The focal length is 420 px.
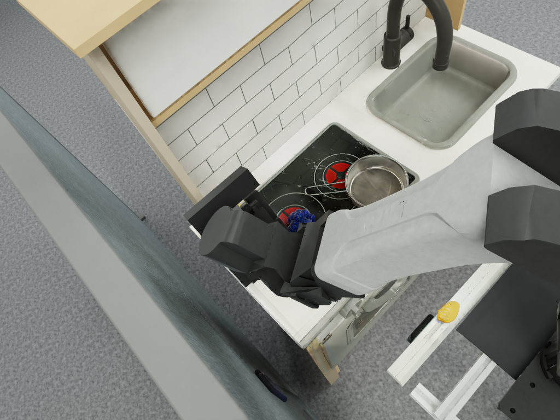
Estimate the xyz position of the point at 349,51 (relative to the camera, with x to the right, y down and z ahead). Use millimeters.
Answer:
(123, -281, 740)

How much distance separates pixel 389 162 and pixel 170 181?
108.2 centimetres

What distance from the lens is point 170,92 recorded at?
441 millimetres

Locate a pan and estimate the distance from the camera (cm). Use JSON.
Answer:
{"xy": [361, 188], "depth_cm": 69.0}

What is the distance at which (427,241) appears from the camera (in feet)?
0.854

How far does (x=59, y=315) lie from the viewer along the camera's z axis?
1408 millimetres

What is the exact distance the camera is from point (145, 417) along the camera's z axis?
1.205 m

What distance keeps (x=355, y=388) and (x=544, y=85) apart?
85.5cm

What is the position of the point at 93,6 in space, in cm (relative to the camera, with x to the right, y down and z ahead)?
(-14.3, -15.6, 32.1)

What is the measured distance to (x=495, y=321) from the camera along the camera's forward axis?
558mm

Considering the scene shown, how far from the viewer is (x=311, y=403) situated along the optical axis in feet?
3.749

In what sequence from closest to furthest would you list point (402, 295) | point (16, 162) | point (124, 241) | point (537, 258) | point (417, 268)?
point (537, 258)
point (417, 268)
point (16, 162)
point (124, 241)
point (402, 295)

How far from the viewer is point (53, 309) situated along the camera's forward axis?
4.668ft

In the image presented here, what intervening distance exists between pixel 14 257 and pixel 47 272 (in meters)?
0.172

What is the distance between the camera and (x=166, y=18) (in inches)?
15.27

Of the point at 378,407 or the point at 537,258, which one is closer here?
the point at 537,258

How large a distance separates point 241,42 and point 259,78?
150 mm

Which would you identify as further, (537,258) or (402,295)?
(402,295)
